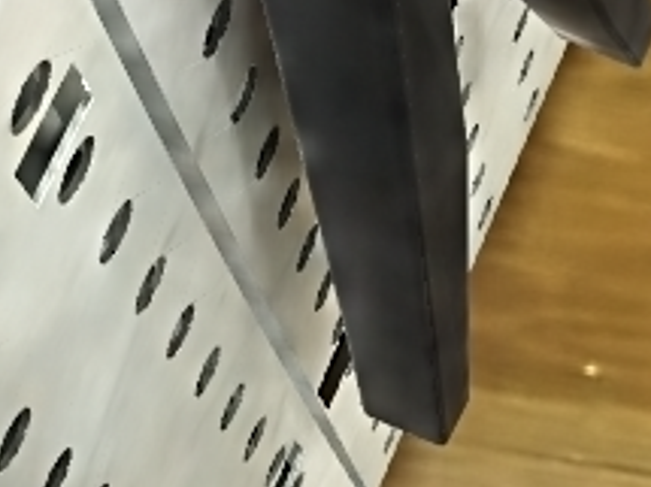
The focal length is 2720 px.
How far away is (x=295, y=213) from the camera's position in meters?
0.388

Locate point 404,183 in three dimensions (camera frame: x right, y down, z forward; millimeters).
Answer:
(9, -7, 323)

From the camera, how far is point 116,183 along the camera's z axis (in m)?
0.295

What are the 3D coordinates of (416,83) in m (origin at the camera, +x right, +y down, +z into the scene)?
(0.010, -0.018, 0.304)

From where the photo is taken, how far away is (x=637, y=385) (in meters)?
0.566

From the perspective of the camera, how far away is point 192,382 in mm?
370

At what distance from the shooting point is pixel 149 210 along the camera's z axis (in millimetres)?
313

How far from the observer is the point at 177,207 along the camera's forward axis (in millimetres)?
324

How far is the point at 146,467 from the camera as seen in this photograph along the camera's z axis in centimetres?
36.5

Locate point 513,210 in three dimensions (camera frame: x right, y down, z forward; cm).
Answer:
(4.0, -0.7, 57.7)

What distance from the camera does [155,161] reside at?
307mm

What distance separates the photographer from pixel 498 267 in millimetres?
574

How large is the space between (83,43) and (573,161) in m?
0.325
